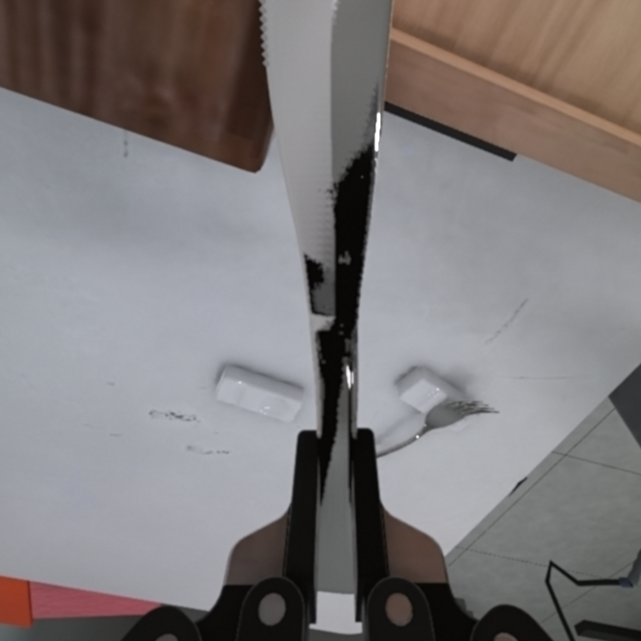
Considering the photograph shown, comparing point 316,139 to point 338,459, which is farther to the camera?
point 338,459

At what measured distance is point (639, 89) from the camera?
18.3 centimetres

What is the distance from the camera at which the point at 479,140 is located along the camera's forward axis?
0.175 metres

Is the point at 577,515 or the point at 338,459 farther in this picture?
the point at 577,515

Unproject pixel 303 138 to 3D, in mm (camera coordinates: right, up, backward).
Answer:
(-3, 32, -70)

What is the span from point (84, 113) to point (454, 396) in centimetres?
33.1

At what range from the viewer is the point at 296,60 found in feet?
0.206

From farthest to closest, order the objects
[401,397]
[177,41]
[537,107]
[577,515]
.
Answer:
1. [577,515]
2. [401,397]
3. [537,107]
4. [177,41]

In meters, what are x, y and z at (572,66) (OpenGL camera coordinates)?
(0.116, 0.118, -0.178)

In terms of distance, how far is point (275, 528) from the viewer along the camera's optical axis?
10.8cm

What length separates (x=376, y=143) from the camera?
6.9 centimetres

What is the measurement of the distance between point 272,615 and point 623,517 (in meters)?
1.810

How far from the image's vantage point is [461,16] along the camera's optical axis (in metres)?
0.168

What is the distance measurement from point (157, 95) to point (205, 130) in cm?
1.4

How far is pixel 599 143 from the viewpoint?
0.398 ft

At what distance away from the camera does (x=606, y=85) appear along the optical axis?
0.598ft

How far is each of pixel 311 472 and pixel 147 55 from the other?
0.111 metres
